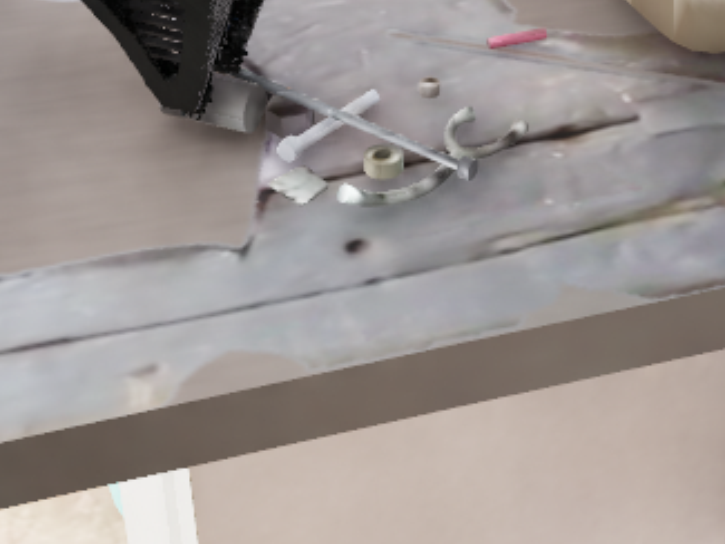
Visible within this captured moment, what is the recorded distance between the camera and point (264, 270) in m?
0.71

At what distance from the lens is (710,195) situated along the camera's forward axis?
2.410 feet

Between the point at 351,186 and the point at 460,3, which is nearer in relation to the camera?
the point at 351,186

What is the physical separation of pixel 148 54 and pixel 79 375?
5.04 inches

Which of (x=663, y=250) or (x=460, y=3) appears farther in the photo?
(x=460, y=3)

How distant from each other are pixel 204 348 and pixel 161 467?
40mm

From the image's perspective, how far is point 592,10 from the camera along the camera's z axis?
32.83 inches

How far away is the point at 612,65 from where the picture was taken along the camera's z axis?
31.56 inches

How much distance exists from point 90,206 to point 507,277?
15.0 centimetres

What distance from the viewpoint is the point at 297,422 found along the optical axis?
0.68 metres

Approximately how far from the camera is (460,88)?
31.25 inches

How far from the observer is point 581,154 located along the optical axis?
0.76m

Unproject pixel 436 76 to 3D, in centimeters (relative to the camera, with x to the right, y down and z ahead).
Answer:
(2.8, -7.4, 80.0)

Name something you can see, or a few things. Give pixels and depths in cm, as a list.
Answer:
- long bolt [469,166]: 72.8 cm

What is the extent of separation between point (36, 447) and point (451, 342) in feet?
0.44

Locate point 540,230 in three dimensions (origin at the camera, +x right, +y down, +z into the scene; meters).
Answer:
(0.061, -0.014, 0.723)

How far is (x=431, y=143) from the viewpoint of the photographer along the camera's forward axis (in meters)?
0.77
